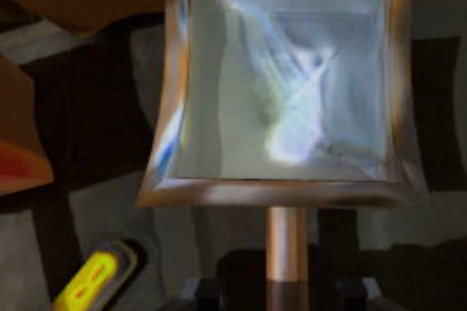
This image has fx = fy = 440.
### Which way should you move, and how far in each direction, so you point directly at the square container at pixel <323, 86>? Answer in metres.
0.018 meters right, 0.082 meters up.

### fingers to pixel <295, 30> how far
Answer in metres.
0.109 meters.

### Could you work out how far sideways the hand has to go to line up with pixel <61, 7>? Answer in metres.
0.124 meters left.

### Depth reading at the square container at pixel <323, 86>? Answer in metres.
0.189 meters.

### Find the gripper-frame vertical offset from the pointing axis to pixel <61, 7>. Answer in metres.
0.122 meters up.

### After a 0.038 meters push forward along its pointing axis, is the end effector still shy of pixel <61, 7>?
Yep.

